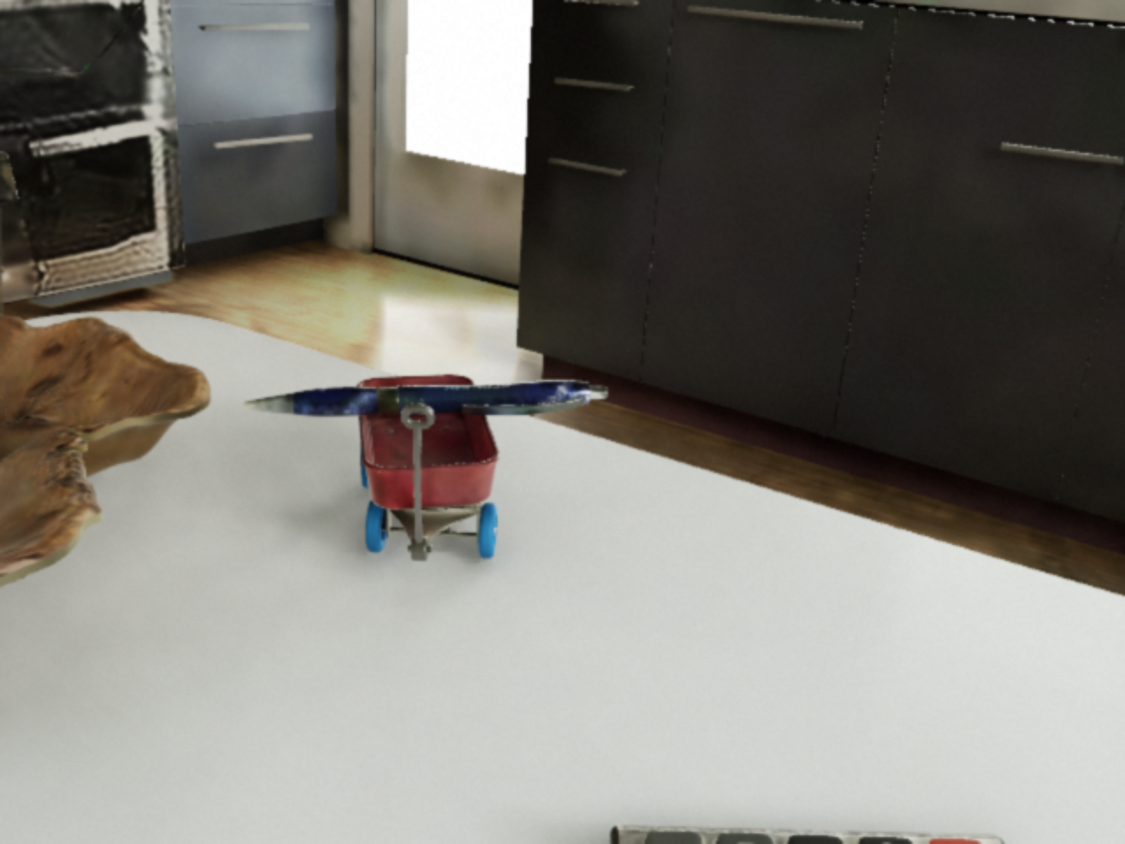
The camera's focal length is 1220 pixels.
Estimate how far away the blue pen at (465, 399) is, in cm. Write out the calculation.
True span ~ 14.3 cm
Edge pixels: (242, 407), (608, 395)
Span in the image = sqrt((608 - 242)**2 + (407 - 395)**2) = 366 px
Distance = focal length * true span / span in the image = 1220 * 14.3 / 366 = 47.7 cm
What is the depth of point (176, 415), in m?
0.46
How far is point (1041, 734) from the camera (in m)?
0.38
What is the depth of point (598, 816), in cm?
33.4
